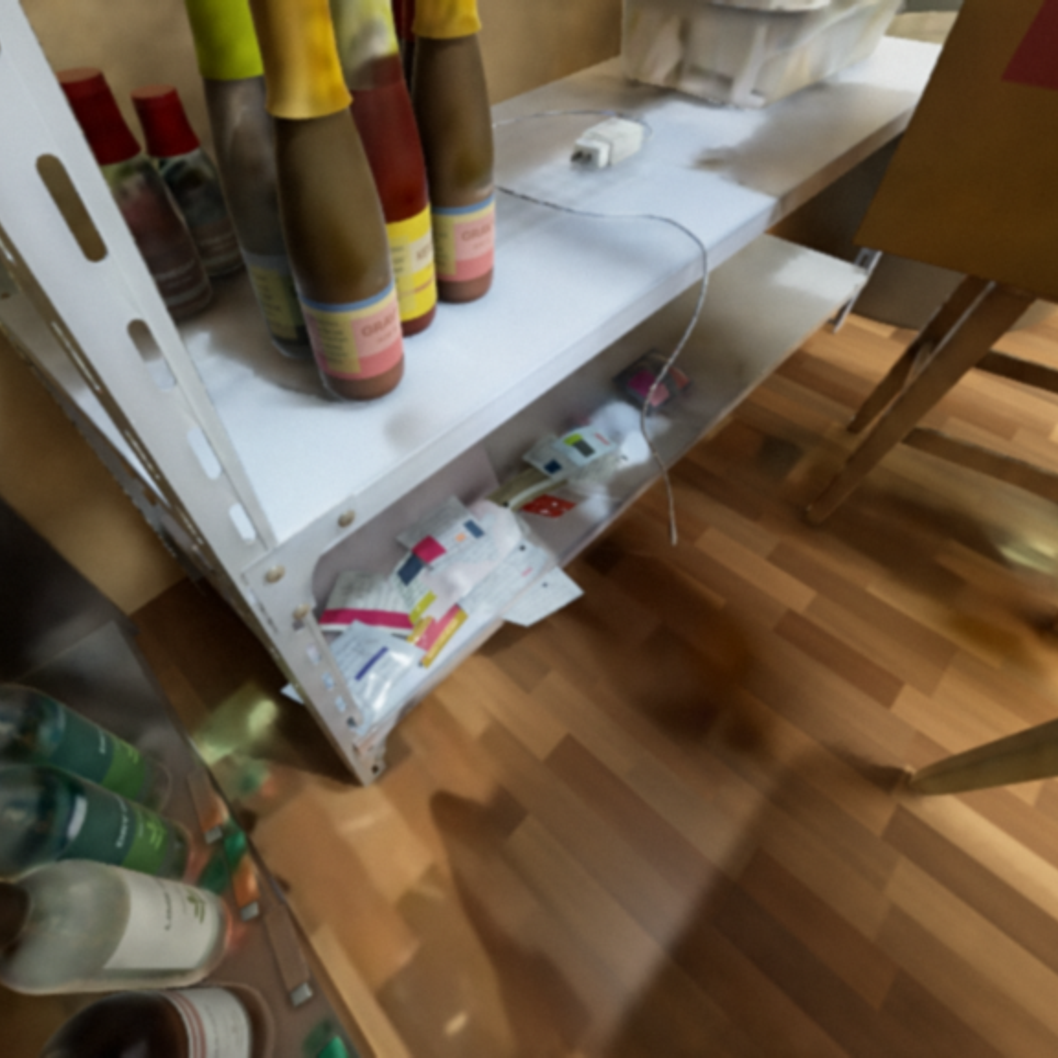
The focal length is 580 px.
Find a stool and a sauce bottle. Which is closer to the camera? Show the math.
Stool: pixel (992, 313), depth: about 57.4 cm
Sauce bottle: pixel (366, 359), depth: about 35.8 cm
Compare the depths: 35.8 < 57.4
Answer: sauce bottle
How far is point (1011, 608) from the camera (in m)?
0.77
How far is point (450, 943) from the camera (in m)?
0.57
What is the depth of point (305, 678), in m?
0.42
